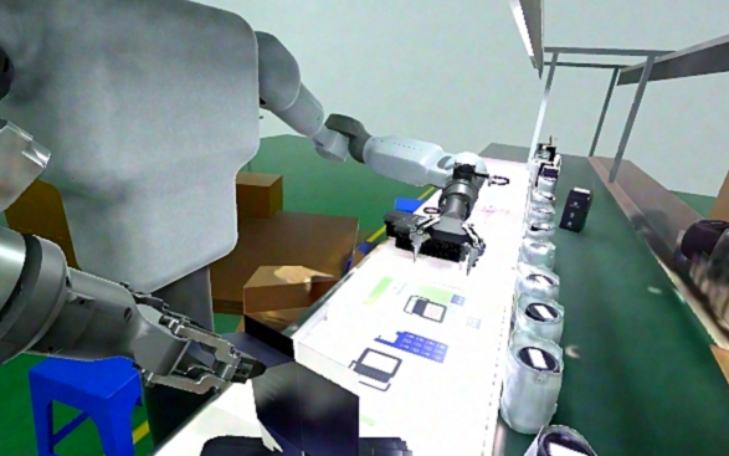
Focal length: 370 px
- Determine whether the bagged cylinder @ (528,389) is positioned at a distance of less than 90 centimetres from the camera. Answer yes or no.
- Yes.
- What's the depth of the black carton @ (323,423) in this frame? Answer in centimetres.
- 38.4 centimetres.
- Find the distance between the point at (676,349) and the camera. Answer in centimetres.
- 85.5 centimetres.
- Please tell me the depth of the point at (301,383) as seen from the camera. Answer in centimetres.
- 38.0 centimetres.
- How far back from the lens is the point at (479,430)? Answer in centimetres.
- 58.5 centimetres.
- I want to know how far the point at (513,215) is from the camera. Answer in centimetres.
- 162.5 centimetres.
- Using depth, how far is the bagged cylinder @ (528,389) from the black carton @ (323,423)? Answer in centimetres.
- 35.6 centimetres.
